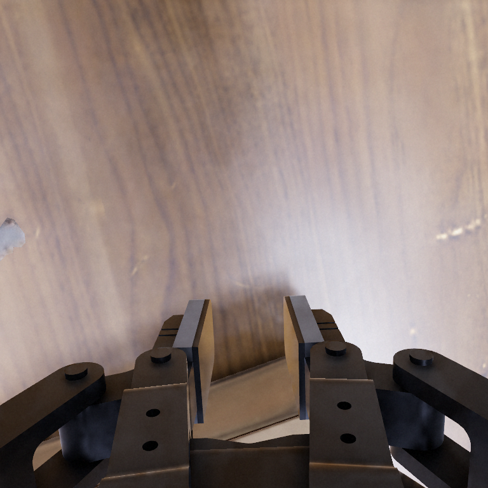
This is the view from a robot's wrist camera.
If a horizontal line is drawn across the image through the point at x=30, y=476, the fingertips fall above it.
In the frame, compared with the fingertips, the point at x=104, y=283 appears higher.
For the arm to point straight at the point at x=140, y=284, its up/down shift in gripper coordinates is 17mm down.
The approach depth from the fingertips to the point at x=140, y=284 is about 94mm.
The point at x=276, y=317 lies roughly 100mm from the fingertips.
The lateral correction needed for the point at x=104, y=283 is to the left.
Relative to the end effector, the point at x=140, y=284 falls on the left.
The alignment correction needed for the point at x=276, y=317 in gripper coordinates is 15mm right and 34mm down.
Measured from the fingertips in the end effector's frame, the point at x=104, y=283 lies 73mm left, 16mm down and 94mm forward.
